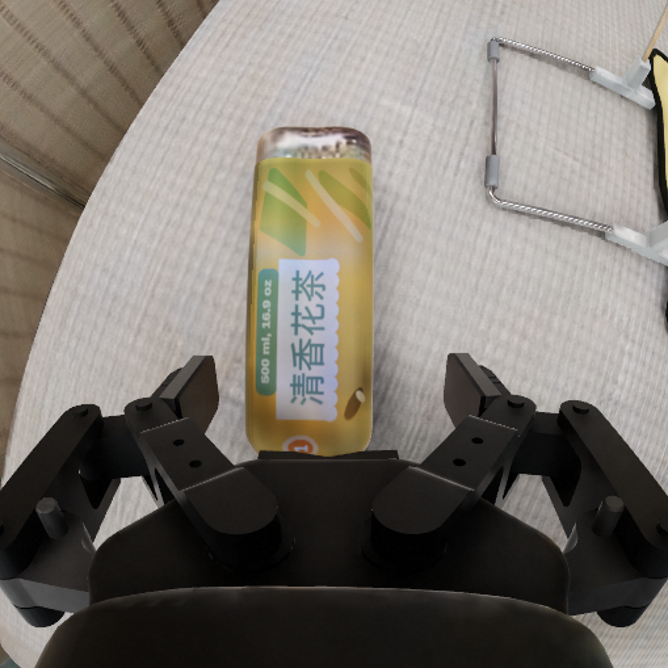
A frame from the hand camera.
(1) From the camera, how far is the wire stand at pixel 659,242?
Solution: The wire stand at pixel 659,242 lies at roughly 20.4 cm from the camera.
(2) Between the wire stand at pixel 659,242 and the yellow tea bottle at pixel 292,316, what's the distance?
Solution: The distance of the wire stand at pixel 659,242 from the yellow tea bottle at pixel 292,316 is about 24.0 cm.
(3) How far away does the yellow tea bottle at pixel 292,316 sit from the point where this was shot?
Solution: Along the camera's viewing axis, the yellow tea bottle at pixel 292,316 is 17.1 cm out.
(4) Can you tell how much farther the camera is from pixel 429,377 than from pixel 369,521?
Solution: The depth of pixel 429,377 minus the depth of pixel 369,521 comes out to 16.4 cm.
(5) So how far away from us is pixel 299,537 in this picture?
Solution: Pixel 299,537 sits 6.3 cm from the camera.
